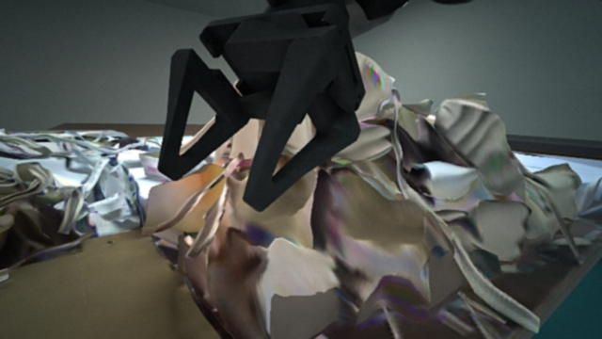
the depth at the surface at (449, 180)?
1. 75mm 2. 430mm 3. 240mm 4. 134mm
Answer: 2. 430mm
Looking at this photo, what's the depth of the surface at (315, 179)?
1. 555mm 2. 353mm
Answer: 2. 353mm
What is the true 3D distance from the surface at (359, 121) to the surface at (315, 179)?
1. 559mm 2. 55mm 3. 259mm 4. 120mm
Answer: 4. 120mm
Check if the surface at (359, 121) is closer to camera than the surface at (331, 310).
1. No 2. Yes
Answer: 1. No
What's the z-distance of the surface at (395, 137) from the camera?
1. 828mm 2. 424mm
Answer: 2. 424mm
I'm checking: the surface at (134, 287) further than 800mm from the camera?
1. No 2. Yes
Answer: 1. No
